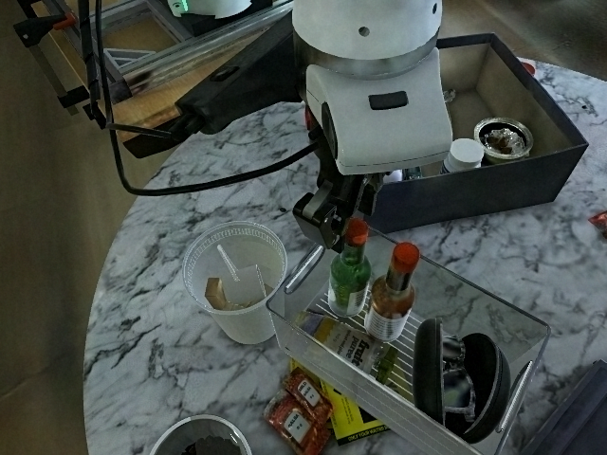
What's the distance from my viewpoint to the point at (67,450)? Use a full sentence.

The depth of the point at (67,450) is 1203 mm.

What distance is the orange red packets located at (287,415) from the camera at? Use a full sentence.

Relative to the camera, the orange red packets located at (287,415) sit at a depth of 513 mm.

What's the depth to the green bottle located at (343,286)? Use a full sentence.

The green bottle located at (343,286) sits 508 mm from the camera.

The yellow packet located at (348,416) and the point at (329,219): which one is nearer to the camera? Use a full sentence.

Between the yellow packet located at (348,416) and the point at (329,219), the one that comes first in depth is the point at (329,219).

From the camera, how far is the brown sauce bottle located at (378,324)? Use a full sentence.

The distance from the camera to the brown sauce bottle located at (378,324) comes out to 518 mm.

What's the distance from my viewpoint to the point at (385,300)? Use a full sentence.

Looking through the camera, the point at (385,300) is about 479 mm away.

